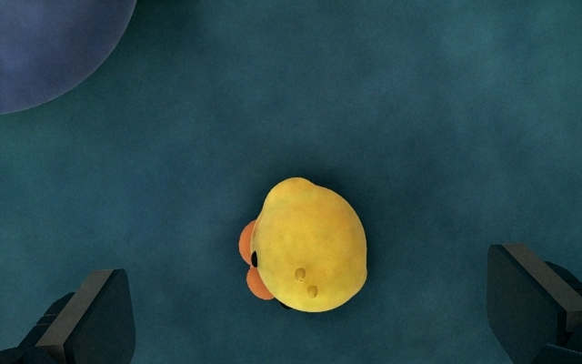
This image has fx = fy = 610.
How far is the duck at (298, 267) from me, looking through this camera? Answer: approx. 0.144 metres
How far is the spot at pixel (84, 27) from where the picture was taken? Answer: approx. 0.106 metres
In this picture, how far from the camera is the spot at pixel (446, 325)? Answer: approx. 0.180 metres
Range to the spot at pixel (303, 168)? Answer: approx. 0.167 metres
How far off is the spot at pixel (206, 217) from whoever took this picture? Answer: approx. 0.171 metres
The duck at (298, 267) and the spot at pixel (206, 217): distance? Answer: approx. 0.038 metres
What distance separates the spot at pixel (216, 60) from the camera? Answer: approx. 0.159 metres
